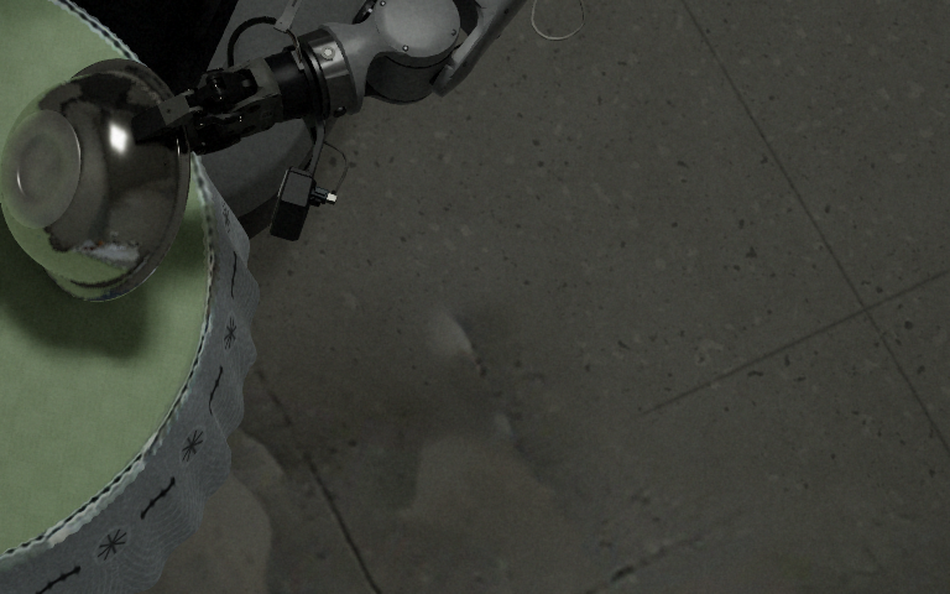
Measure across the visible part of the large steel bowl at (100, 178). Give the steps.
Real size ≈ 18.0 cm
Edge pixels: (50, 86), (152, 273)
Size in pixels = sqrt((152 - 50)^2 + (273 - 86)^2) = 213 px
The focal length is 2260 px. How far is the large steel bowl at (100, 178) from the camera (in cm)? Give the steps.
Distance = focal length * real size / size in pixels = 2260 * 18.0 / 213 = 191.0 cm
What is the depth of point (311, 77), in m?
1.91
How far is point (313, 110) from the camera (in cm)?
192.2
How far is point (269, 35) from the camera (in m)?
2.76
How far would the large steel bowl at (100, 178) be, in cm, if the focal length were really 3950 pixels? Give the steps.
Distance = focal length * real size / size in pixels = 3950 * 18.0 / 213 = 333.8 cm
